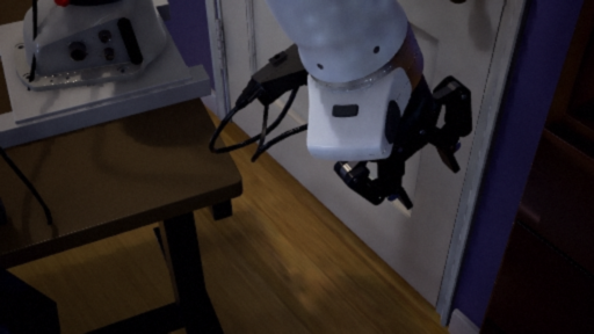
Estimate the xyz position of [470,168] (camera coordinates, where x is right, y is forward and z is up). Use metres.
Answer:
(0.346, 1.426, -0.003)

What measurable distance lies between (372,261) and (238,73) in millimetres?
677

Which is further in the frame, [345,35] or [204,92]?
[204,92]

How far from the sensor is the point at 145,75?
103.5 cm

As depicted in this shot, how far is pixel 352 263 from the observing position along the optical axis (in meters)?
1.90

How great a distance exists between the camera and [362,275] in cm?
187.1

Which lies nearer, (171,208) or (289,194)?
(171,208)

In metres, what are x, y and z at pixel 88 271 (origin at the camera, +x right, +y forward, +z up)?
(-0.550, 1.886, -0.277)

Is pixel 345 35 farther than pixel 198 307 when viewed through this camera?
No

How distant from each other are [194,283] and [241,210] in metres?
0.59

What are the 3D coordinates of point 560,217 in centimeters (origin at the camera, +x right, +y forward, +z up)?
(24.8, 67.2, -4.7)

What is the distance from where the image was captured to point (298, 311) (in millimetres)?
1794

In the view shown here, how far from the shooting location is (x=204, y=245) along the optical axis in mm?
1947

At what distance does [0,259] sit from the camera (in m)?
0.85

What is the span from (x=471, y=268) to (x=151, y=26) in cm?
91.0

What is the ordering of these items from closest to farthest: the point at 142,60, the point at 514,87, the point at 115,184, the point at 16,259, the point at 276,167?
the point at 16,259, the point at 115,184, the point at 142,60, the point at 514,87, the point at 276,167

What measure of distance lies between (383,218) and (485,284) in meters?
0.33

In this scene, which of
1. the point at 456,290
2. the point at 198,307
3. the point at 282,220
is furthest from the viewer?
the point at 282,220

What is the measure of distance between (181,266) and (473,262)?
2.077 ft

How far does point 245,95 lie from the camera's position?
0.64 metres

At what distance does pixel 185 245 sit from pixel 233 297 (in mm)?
494

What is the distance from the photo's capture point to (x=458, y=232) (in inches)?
61.27

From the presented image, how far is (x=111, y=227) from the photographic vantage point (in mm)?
894
